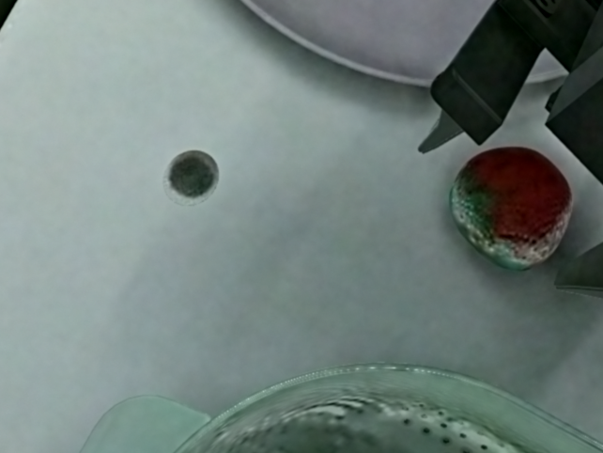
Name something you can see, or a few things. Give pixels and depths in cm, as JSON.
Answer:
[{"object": "red strawberry", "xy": [496, 220], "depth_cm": 36.0}]

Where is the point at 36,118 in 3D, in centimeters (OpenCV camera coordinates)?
(-11.2, -4.5, 41.7)

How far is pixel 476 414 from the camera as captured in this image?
0.342 metres

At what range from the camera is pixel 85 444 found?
294 millimetres

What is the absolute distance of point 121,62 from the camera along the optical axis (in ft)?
1.378

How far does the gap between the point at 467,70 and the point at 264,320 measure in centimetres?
17.0

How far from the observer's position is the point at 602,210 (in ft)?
1.299

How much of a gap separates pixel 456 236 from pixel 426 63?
0.073m

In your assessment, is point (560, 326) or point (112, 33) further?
point (112, 33)

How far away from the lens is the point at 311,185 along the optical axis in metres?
0.405

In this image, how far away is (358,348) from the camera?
0.391 m

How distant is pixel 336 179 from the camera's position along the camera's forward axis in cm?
40.5

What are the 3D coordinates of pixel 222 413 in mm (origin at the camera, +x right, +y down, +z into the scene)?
(-24, 57, 293)

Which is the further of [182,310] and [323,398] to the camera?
[182,310]

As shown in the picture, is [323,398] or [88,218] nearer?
[323,398]

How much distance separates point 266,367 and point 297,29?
0.461ft

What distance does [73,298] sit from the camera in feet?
1.318

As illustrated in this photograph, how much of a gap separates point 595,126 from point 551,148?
213 mm
